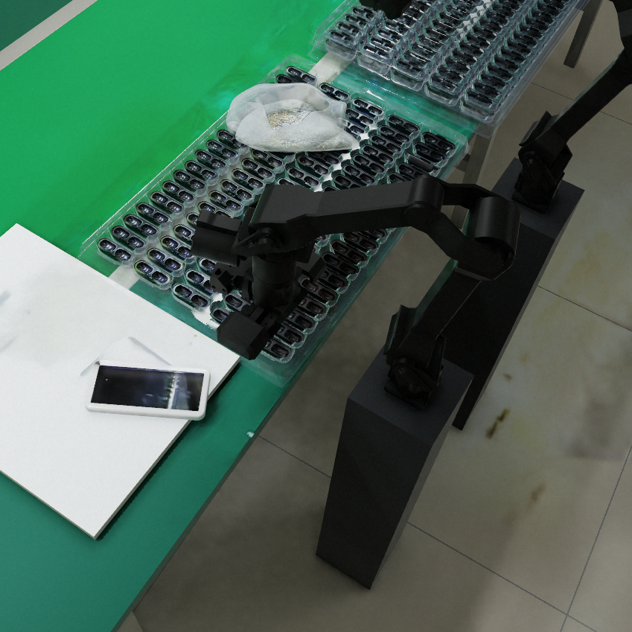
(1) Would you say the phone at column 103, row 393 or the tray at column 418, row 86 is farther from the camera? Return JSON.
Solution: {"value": "tray"}
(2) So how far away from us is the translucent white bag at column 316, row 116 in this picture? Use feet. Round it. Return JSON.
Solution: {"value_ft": 5}
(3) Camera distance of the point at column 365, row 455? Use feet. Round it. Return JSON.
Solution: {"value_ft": 4}
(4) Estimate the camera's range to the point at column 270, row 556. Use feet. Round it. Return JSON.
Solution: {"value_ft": 6}
